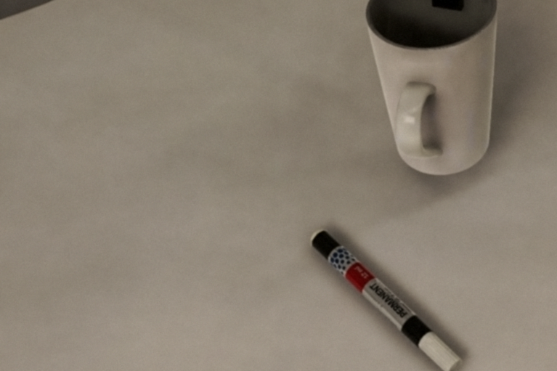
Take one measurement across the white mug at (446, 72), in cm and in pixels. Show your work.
Actual span ≈ 7.6 cm
Edge pixels: (378, 72), (493, 72)
Span in pixels = 493 - 378 = 115 px
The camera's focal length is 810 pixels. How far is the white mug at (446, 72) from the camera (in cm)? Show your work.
Depth = focal length × actual span / span in pixels = 810 × 7.6 / 115 = 53.5 cm
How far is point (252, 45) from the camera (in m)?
0.771
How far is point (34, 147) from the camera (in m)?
0.701
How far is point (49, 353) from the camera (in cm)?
55.7
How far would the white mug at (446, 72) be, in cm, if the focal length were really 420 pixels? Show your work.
Depth = focal length × actual span / span in pixels = 420 × 7.6 / 115 = 27.8 cm
